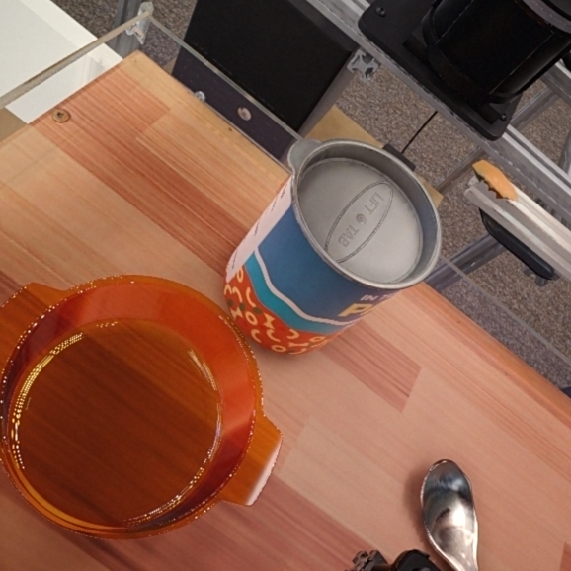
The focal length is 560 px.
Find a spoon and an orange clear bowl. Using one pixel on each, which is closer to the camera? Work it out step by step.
Spoon: pixel (448, 537), depth ≈ 25.2 cm
Orange clear bowl: pixel (168, 413), depth ≈ 22.2 cm
Comparison: 22.2 < 25.2
Closer to the camera: orange clear bowl
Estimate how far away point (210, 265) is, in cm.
26.3
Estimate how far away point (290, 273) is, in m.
0.209
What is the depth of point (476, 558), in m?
0.250
